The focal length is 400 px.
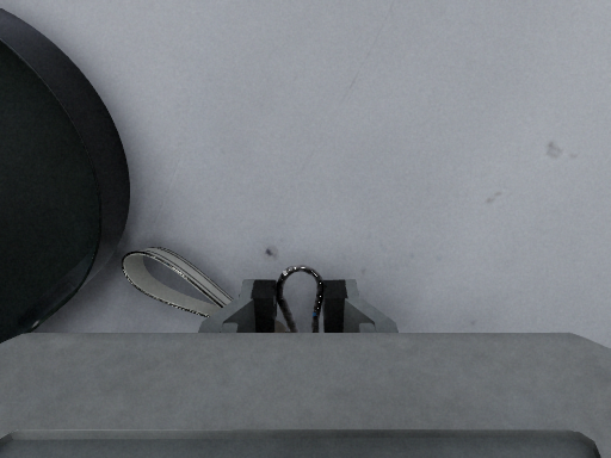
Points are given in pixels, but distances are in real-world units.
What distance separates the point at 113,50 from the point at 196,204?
7.7 cm

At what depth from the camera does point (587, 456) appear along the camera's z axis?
0.316 ft

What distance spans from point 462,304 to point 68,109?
210mm

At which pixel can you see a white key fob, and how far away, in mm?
(209, 289), 196 mm

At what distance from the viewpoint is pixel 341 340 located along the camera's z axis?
0.128 meters

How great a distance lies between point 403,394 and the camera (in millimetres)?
110

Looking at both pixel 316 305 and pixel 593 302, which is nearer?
pixel 316 305

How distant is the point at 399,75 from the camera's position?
17.8cm

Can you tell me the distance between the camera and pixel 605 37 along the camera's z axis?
17.1 cm

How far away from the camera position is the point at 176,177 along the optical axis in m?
0.198

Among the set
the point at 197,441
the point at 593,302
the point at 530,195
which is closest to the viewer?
the point at 197,441

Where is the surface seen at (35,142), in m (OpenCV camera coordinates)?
(-0.127, -0.041, 0.191)

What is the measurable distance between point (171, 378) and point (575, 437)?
0.349 ft

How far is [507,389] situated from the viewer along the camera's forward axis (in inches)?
4.37

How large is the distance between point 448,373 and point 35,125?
0.663 feet

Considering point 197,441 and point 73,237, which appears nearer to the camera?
point 197,441

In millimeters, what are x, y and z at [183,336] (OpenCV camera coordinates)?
(-40, 35, 131)

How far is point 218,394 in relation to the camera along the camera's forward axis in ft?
0.360
